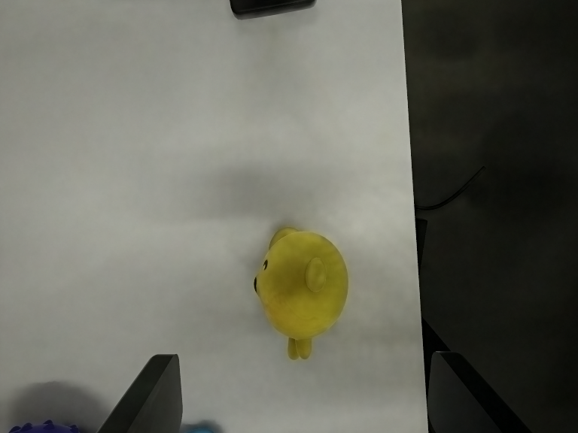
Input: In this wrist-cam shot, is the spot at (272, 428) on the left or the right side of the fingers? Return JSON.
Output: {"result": "left"}
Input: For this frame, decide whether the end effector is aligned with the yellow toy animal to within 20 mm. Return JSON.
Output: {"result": true}
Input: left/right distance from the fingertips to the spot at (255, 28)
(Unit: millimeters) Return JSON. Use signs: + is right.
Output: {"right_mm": -23}
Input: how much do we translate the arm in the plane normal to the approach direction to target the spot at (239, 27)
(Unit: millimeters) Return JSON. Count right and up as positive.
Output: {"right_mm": -32, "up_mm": 132}
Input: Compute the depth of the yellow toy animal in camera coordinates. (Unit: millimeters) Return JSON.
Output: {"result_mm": 111}
